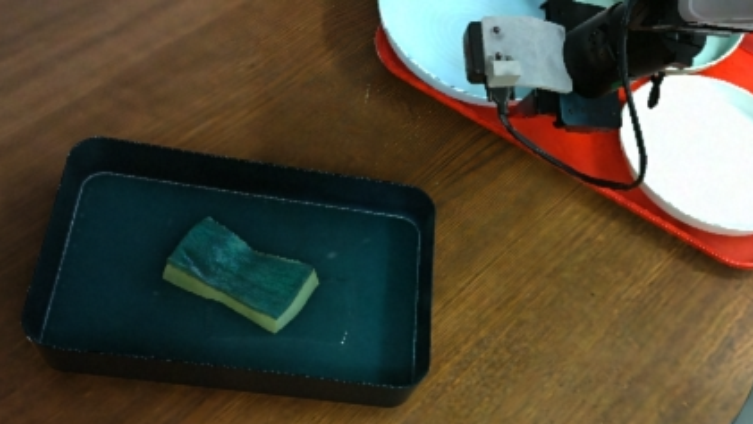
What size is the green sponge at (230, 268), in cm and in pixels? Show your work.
True size ≈ 9.8 cm
Edges: (178, 243), (303, 304)
Size in pixels = √((303 − 178)² + (304 − 243)²) = 139 px
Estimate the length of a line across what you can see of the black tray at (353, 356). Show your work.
True size ≈ 27.3 cm
Edges: (41, 249), (432, 293)
Size in pixels = √((432 − 41)² + (293 − 249)²) = 393 px
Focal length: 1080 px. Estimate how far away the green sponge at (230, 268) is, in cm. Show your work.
Distance = focal length × true size ÷ size in pixels = 1080 × 9.8 ÷ 139 = 76.1 cm
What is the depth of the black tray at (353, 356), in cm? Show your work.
Distance = focal length × true size ÷ size in pixels = 1080 × 27.3 ÷ 393 = 75.0 cm
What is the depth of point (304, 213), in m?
0.837
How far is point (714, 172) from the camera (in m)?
0.984
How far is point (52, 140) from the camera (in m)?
0.829
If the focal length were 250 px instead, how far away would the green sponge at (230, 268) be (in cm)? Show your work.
Distance = focal length × true size ÷ size in pixels = 250 × 9.8 ÷ 139 = 17.6 cm
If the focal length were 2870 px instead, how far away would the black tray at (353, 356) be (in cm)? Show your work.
Distance = focal length × true size ÷ size in pixels = 2870 × 27.3 ÷ 393 = 199.4 cm
